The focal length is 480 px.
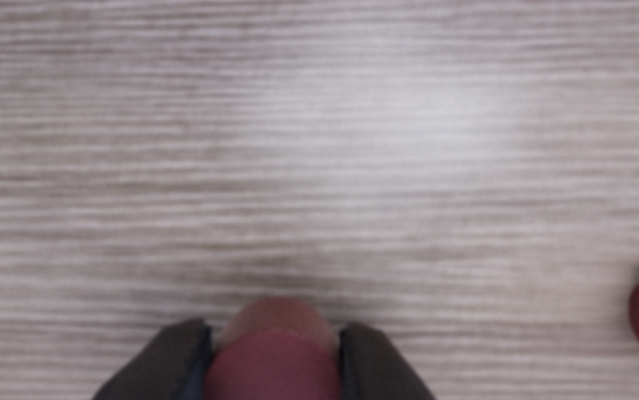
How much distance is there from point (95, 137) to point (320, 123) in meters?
0.064

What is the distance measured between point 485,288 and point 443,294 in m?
0.013

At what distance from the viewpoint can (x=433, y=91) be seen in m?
0.136

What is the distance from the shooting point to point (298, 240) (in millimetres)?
145

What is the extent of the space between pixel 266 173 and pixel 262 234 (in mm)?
18

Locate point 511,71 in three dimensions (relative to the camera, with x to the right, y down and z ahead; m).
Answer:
(0.053, -0.035, 0.136)

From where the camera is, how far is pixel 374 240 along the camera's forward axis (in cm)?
14.6

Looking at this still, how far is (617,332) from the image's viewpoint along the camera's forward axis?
156 mm

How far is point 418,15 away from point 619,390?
13.7 cm

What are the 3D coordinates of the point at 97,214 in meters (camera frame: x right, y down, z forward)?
(-0.066, 0.004, 0.141)

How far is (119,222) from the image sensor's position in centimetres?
14.2

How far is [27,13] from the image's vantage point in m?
0.128

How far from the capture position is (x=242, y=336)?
110 mm

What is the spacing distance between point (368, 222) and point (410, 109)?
35 mm

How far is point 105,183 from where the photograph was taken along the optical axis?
0.139m

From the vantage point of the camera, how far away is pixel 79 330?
15.0cm

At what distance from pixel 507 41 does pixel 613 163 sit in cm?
4.8

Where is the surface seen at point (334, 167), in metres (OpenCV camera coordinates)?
(0.004, -0.009, 0.140)
